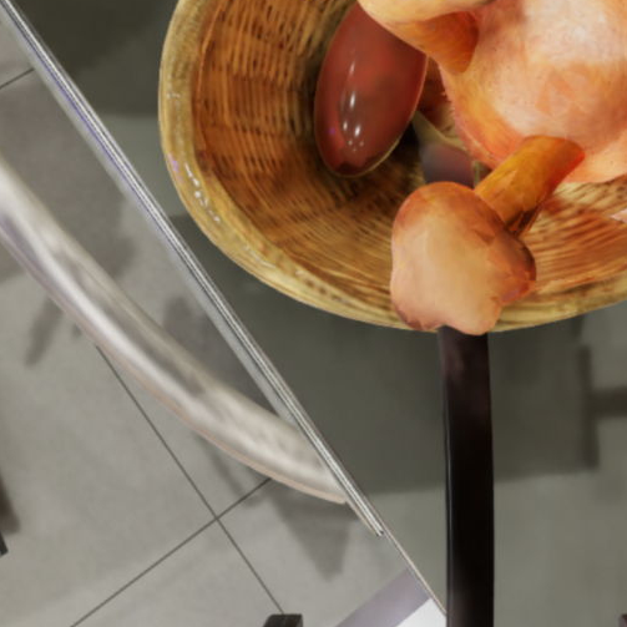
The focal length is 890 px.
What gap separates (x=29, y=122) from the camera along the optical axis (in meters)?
1.18

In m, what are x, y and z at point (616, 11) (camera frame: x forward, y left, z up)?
(0.210, -0.076, 0.076)

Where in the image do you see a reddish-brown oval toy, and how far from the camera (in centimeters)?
(373, 95), 27.7 centimeters

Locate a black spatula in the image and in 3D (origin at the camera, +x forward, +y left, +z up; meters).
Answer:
(478, 511), at (0.228, -0.042, -0.050)

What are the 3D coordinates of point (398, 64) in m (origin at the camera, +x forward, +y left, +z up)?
(0.279, -0.027, 0.080)

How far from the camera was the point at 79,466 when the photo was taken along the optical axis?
113.6 cm

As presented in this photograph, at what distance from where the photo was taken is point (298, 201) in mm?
282

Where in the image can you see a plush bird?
(542, 60)

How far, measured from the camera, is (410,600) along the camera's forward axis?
14.94 inches

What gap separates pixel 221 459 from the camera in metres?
1.15

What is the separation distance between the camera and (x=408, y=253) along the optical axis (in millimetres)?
197

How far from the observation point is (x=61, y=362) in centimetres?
114.7

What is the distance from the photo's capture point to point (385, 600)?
0.41m
